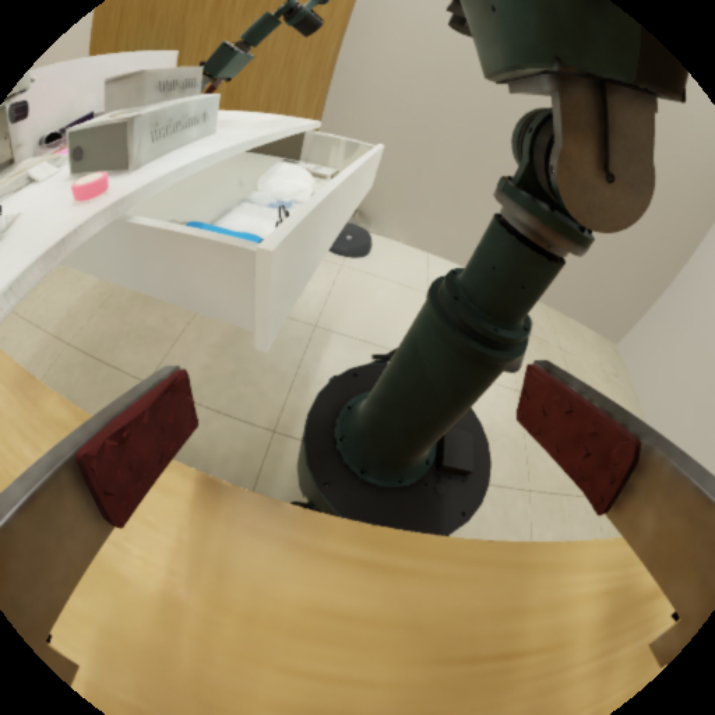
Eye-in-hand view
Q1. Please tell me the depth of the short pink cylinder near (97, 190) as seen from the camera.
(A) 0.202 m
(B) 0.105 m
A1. A

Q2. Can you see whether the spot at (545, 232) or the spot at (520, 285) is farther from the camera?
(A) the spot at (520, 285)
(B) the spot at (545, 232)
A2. A

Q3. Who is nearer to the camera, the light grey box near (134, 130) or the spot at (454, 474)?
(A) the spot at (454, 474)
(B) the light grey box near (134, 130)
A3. B

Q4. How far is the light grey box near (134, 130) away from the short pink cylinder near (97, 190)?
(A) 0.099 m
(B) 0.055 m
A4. A

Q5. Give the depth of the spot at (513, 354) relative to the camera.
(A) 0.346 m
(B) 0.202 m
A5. A

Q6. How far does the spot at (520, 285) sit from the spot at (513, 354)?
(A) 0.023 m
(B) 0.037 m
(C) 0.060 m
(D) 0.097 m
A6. D

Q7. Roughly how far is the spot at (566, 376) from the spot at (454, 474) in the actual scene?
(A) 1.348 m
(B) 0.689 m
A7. B

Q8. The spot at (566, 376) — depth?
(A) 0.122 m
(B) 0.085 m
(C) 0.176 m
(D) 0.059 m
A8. D

